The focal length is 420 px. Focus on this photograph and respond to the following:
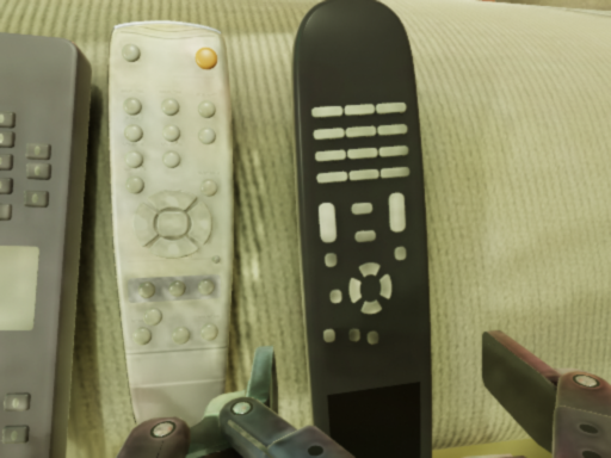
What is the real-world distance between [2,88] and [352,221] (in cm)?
14.4

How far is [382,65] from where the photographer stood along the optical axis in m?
0.163

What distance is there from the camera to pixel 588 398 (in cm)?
10.2

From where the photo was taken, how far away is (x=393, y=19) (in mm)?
163

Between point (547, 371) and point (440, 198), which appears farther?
point (440, 198)

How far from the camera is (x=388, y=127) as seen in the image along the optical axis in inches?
6.51

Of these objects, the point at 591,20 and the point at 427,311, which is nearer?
the point at 427,311

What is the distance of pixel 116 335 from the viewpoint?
191 millimetres

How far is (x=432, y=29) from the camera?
25.4cm

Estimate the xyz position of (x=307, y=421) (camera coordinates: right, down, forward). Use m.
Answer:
(0.001, 0.100, 0.216)

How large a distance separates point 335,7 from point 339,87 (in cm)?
3.0

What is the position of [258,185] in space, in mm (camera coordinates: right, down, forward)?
(-22, -20, 195)

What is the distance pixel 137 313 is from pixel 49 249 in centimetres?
4.0

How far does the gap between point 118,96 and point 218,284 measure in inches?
3.28

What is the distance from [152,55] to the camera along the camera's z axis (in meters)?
0.164

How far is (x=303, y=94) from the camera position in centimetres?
16.1

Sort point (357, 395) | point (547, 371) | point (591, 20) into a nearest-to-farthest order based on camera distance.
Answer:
point (547, 371) < point (357, 395) < point (591, 20)
